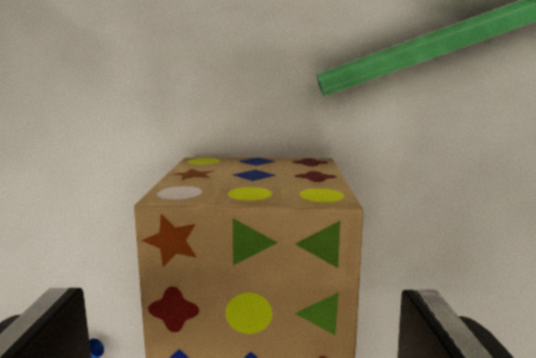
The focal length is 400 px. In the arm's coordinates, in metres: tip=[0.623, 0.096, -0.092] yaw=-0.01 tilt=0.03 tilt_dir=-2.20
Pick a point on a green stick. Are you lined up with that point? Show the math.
Green stick: at (476, 26)
Spot straight below the gripper: (244, 295)
Offset right in the picture ≈ 0.069 m
Offset up in the picture ≈ 0.071 m
Picture right, in the arm's axes = (cos(yaw), sin(yaw)) = (cos(-0.01), sin(-0.01)) = (1.000, -0.010)
Picture up, in the arm's axes = (-sin(yaw), cos(yaw)) = (0.010, 1.000)
Move = offset right · picture right + offset up · picture up = 0.069 · (1.000, -0.010) + 0.071 · (0.010, 1.000) = (0.070, 0.070) m
New position = tip + move = (0.623, 0.096) + (0.070, 0.070) = (0.693, 0.166) m
Length of the move = √(0.070² + 0.070²) = 0.099 m
Lined up (within 0.02 m)? 0.099 ≥ 0.02, so no
